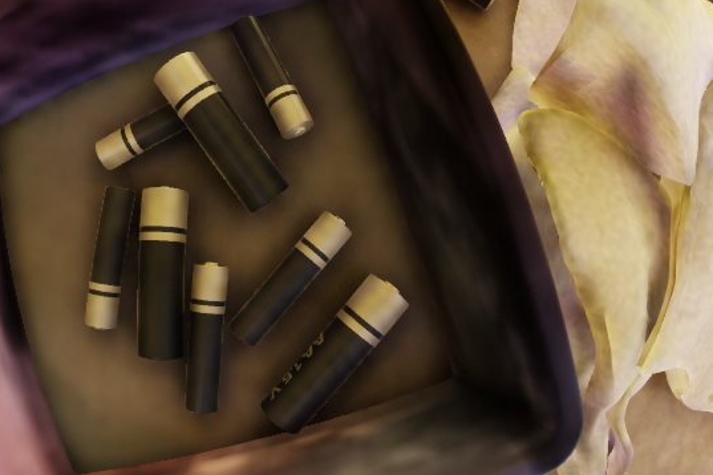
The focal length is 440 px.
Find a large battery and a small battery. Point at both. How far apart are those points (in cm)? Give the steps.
Large battery: pixel (359, 340), depth ~ 11.4 cm
Small battery: pixel (201, 341), depth ~ 11.7 cm
Offset across the image ~ 4.4 cm
Depth offset = 11.7 - 11.4 = 0.3 cm
Total distance = sqrt(offset across the image**2 + depth offset**2) = sqrt(4.4**2 + 0.3**2) = 4.4 cm
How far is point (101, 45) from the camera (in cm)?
12.4
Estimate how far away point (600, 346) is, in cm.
8.6
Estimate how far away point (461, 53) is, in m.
0.091
